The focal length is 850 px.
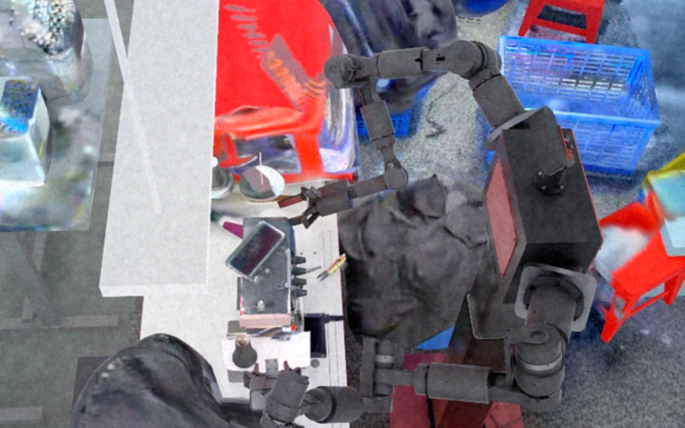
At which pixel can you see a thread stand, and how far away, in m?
[260, 189], 2.371 m

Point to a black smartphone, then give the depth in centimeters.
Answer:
(261, 248), 219.7 centimeters

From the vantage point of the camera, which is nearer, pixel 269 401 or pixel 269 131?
pixel 269 401

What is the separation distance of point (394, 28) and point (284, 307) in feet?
4.709

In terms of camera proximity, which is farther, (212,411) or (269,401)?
(212,411)

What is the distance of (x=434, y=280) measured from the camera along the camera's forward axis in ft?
9.527

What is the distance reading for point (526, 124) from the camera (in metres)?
2.053

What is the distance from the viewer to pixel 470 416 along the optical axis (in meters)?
2.813

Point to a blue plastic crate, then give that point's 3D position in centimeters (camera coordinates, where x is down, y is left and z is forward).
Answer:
(613,144), at (-30.2, -116.8, 367.2)

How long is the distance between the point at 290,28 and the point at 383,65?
511 millimetres

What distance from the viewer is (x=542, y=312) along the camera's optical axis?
173.1cm

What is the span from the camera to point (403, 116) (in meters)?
3.643

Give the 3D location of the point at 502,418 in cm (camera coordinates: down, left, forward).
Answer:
(72.0, -56.3, 299.5)

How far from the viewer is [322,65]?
254.8cm

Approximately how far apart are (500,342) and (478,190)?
0.939 m

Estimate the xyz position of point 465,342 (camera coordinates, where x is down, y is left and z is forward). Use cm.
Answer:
(36.9, -35.1, 243.4)

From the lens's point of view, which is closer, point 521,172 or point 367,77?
point 521,172

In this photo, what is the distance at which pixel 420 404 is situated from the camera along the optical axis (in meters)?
3.011

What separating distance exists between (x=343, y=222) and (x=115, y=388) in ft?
3.915

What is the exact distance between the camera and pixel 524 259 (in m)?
1.841
